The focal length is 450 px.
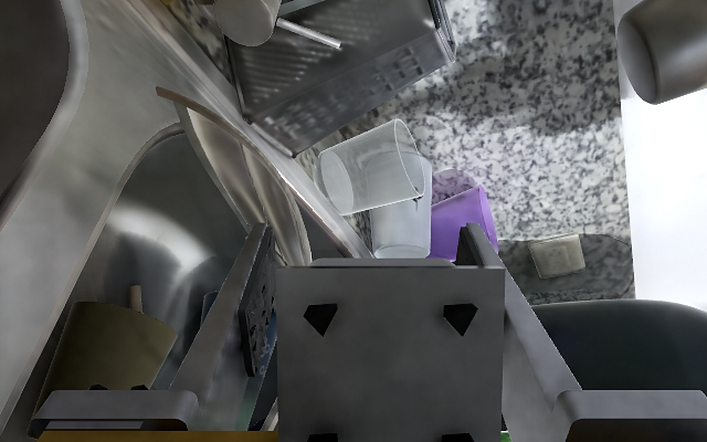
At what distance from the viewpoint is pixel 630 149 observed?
58.4 centimetres

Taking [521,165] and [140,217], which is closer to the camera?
[140,217]

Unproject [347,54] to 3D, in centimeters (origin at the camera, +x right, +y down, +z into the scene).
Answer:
(-0.5, -12.8, 34.9)

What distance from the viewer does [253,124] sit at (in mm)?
377

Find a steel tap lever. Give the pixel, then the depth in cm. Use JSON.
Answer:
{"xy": [285, 25], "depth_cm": 30.9}

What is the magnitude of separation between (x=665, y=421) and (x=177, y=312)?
46.6 cm

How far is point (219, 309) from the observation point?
0.368 feet

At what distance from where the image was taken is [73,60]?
0.25m

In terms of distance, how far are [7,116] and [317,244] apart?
291 mm

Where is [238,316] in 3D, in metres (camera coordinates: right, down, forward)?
(-0.029, 0.024, 0.114)

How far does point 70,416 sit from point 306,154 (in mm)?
400

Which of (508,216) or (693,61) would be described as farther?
(508,216)

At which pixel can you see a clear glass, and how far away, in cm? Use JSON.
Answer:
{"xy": [369, 166], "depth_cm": 44.2}

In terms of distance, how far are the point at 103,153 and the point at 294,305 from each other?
0.792ft

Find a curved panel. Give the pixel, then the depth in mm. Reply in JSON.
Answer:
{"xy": [263, 197], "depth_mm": 254}

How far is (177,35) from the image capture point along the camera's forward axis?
325mm

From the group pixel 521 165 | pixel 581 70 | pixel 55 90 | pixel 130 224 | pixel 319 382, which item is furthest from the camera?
pixel 521 165

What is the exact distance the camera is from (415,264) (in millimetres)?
65

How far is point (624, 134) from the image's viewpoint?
564 mm

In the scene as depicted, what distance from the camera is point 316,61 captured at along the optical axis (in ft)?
1.17
